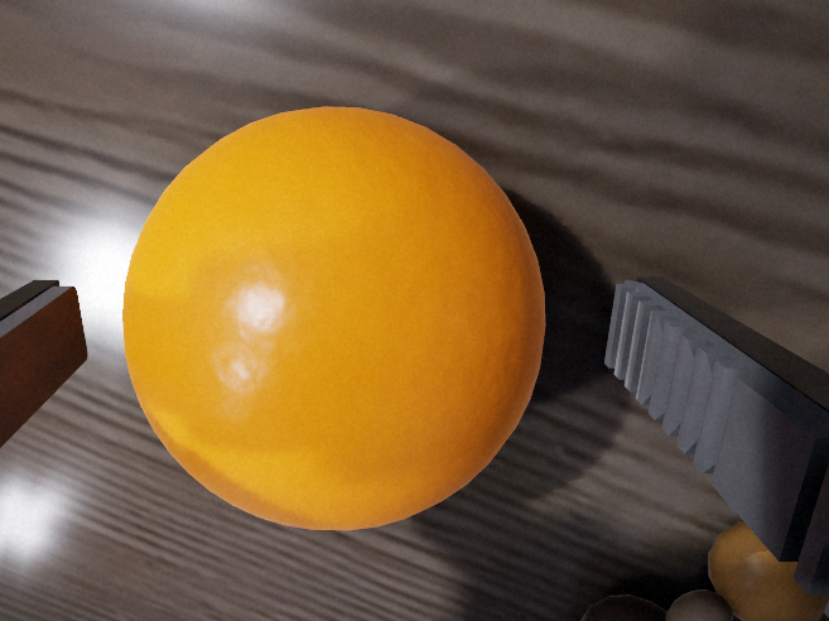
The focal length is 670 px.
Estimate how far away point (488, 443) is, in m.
0.08
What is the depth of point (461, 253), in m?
0.07
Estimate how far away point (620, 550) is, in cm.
12.7
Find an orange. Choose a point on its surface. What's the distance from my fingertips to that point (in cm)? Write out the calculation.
Where the fingertips would meet: at (345, 321), depth ≈ 9.8 cm
Orange: at (340, 270), depth ≈ 6.7 cm
Ahead = object depth − fingertip depth = 6.7 − 9.8 = -3.1 cm
Right of the fingertips ≈ -0.1 cm
Down from the fingertips ≈ -0.3 cm
Straight-line distance = √(ahead² + right² + down²) = √((-3.1)² + (-0.1)² + (-0.3)²) = 3.1 cm
